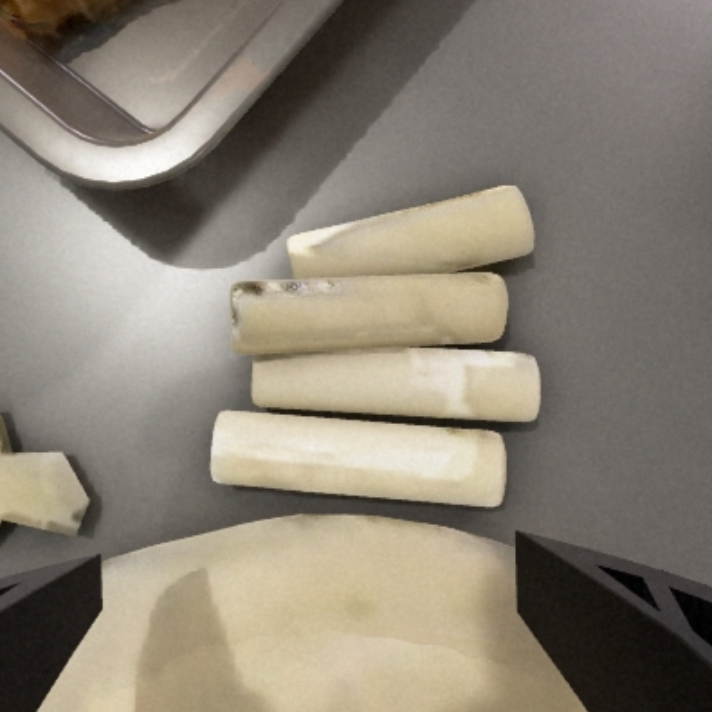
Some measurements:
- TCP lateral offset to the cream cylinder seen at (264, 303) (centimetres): left by 1.1
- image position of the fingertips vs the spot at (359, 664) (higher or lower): higher
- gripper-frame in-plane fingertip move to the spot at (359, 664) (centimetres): right by 1.3 / down by 3.4
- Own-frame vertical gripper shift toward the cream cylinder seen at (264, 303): up
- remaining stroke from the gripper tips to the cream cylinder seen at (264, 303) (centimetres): 4.3
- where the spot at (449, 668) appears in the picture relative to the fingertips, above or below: below
